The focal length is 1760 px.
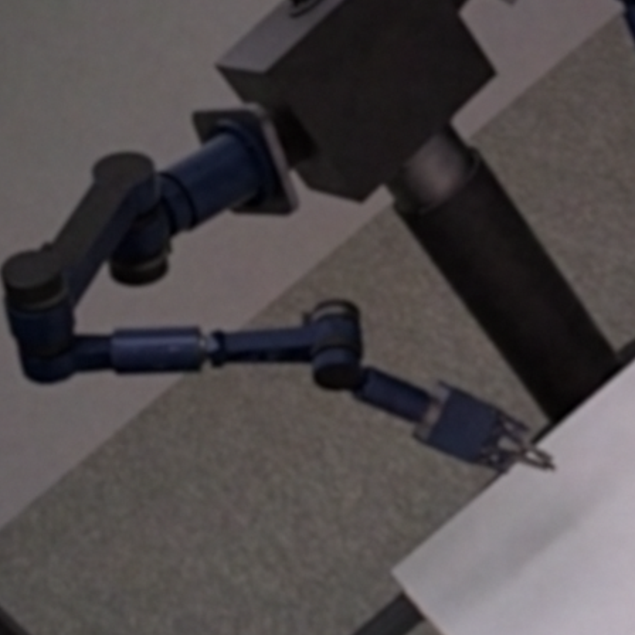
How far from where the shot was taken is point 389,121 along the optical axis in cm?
254.5

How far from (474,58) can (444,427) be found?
0.631 m

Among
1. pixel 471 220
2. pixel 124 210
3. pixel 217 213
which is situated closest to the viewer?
pixel 124 210

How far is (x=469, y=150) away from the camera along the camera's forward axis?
2668 millimetres

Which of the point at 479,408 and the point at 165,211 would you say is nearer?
the point at 479,408

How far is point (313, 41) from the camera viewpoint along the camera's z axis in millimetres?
2474

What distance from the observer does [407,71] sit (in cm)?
254.4

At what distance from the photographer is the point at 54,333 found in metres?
2.149

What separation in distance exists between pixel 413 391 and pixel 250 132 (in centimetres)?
49.5

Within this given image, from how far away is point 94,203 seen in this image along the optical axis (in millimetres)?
2306

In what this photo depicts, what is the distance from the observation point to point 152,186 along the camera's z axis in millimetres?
2365

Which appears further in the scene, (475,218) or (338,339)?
(475,218)

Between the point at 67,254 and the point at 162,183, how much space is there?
252mm

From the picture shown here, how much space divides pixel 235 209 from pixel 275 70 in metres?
0.239

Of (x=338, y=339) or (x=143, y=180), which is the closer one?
(x=338, y=339)

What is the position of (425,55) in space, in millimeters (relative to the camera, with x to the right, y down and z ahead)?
(156, -373, 2552)

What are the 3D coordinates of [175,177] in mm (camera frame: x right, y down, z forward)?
(-192, -188, 2436)

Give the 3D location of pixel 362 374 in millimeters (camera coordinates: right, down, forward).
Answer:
(54, 70, 2162)

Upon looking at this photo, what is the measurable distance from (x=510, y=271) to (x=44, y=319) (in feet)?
2.746

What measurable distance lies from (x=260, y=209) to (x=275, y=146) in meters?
0.121

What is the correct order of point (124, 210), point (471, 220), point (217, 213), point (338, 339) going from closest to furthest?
1. point (338, 339)
2. point (124, 210)
3. point (217, 213)
4. point (471, 220)

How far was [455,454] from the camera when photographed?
2.242m

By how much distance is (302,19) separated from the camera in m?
2.519
